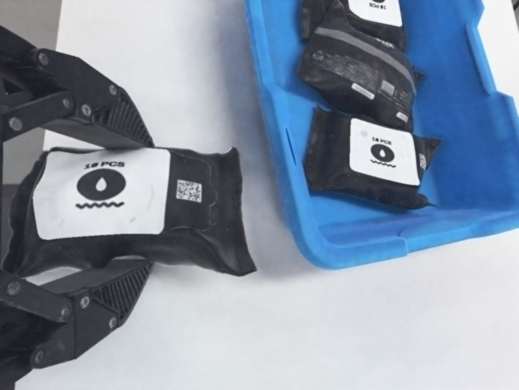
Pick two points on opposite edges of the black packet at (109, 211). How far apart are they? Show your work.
Real size ≈ 12.5 cm
Edges: (9, 212), (242, 210)
Size in pixels = √((242 − 9)² + (212 − 210)²) = 233 px
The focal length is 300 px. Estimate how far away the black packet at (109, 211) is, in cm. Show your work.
Depth = focal length × real size / size in pixels = 300 × 12.5 / 233 = 16.1 cm
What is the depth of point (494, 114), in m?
0.275
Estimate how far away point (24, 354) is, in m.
0.094
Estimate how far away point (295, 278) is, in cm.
25.1
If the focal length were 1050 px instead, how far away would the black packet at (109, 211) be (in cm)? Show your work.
Depth = focal length × real size / size in pixels = 1050 × 12.5 / 233 = 56.3 cm
